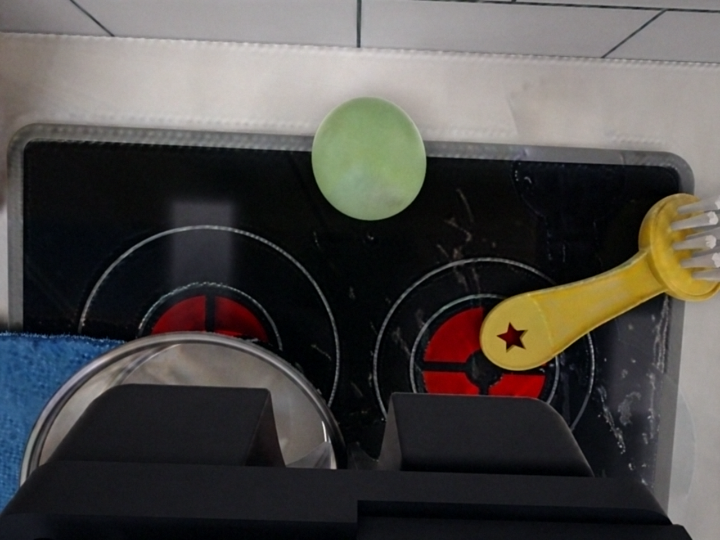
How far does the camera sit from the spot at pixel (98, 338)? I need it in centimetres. 17.6 cm
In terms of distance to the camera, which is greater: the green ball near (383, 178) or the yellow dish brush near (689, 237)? The yellow dish brush
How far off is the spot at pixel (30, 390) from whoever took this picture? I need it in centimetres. 17.0 cm
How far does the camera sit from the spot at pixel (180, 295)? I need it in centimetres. 17.5 cm
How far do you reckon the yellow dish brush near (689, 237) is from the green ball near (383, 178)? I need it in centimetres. 11.9 cm
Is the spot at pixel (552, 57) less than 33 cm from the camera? Yes
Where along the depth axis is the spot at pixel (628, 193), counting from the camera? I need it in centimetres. 17.4 cm
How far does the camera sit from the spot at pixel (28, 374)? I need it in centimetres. 17.0 cm
